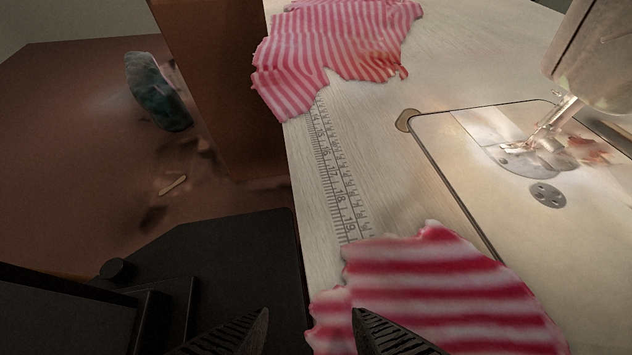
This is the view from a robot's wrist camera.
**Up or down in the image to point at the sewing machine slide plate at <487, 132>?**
up

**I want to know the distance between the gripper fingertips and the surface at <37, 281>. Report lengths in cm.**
38.9 cm

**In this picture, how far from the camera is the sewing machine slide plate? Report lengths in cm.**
22.6 cm

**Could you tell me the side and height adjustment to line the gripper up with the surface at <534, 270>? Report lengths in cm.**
right by 14.5 cm; up by 0.6 cm

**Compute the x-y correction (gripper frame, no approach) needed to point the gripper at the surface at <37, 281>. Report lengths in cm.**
left by 34.6 cm; down by 7.0 cm

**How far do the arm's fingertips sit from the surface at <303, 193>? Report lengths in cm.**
9.0 cm

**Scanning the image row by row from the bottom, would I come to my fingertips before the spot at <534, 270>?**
yes

